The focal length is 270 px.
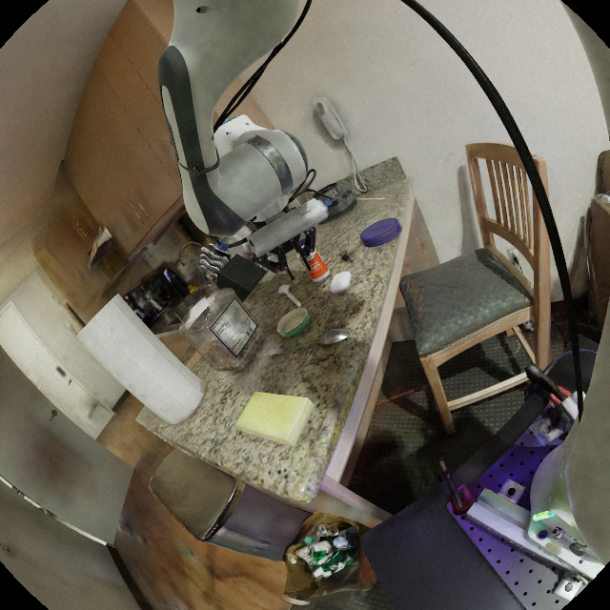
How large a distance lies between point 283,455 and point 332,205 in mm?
389

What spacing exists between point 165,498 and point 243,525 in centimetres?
33.6

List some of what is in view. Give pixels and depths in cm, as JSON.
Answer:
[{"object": "yellow sponge", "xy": [258, 417], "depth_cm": 37.6}, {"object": "white paper towel roll", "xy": [166, 397], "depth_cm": 48.7}, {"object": "clear container", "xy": [208, 309], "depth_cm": 50.3}, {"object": "white corded gadget", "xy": [322, 106], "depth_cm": 91.9}, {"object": "wooden chair", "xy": [493, 298], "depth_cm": 72.7}]

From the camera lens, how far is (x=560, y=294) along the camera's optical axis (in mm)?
1012

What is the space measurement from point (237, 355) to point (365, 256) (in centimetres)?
37.7

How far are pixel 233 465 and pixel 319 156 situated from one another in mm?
1230

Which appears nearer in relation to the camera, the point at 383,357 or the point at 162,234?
the point at 383,357

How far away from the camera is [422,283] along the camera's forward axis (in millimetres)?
984

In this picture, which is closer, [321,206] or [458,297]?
[321,206]

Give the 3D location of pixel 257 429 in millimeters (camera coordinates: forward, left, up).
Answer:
(357, 67, -176)

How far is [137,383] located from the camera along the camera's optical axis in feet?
1.499

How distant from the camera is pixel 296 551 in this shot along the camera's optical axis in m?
0.694

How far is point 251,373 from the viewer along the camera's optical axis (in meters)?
0.523

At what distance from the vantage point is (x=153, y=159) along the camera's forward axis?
1086 mm

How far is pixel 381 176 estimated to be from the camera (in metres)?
1.077

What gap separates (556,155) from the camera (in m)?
0.662

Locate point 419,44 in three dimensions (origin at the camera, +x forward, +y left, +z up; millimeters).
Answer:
(634, -433, 984)
